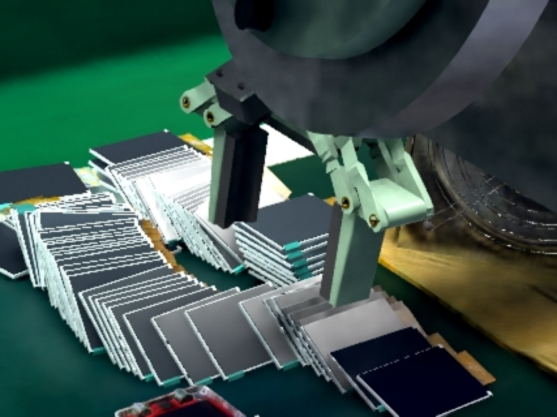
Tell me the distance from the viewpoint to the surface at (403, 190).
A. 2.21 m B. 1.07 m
B.
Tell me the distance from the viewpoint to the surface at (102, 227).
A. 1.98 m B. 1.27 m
B.
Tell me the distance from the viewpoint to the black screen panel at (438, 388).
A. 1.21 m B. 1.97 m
A.
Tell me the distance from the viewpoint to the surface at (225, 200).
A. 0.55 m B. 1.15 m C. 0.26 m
B.
